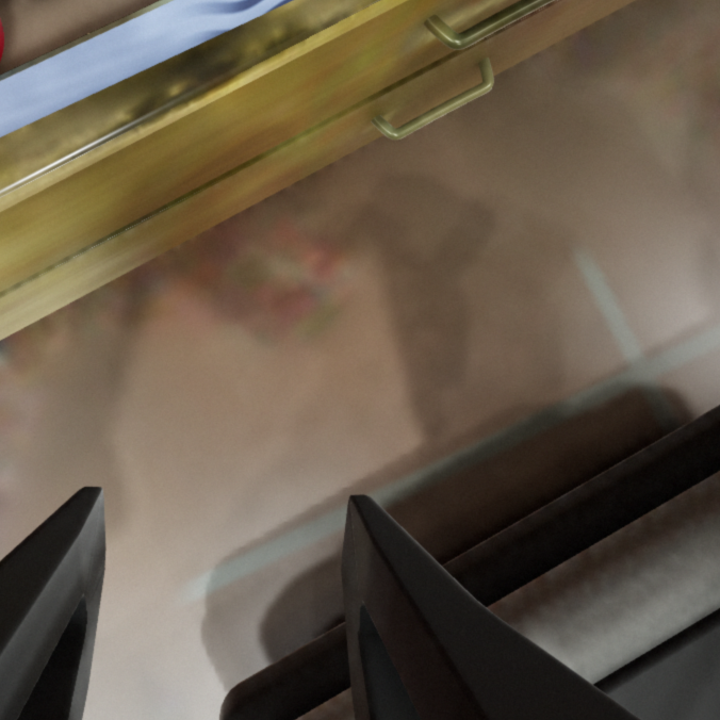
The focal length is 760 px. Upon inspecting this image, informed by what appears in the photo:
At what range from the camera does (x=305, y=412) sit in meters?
0.638

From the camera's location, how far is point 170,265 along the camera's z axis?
61.6 centimetres

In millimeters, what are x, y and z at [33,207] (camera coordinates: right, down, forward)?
(-138, -64, 298)

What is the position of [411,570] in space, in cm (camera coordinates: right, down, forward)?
(0.5, 2.2, 8.8)

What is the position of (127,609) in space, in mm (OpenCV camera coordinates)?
(-188, 198, 614)

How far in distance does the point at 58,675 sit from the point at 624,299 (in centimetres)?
65.1

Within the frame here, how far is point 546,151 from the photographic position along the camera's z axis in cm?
67.2

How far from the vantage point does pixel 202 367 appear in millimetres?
622

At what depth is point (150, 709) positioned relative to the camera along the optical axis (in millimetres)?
619

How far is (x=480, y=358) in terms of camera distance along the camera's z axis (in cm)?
66.4

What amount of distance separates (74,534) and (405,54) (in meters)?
0.358

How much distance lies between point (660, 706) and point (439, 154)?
41.6 centimetres

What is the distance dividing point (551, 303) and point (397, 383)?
14.8cm

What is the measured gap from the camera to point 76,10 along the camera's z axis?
24.8cm

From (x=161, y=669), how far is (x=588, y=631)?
1.086 feet

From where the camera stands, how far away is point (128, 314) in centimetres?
61.0

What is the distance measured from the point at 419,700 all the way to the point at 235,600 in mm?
583

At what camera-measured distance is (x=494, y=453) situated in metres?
0.667
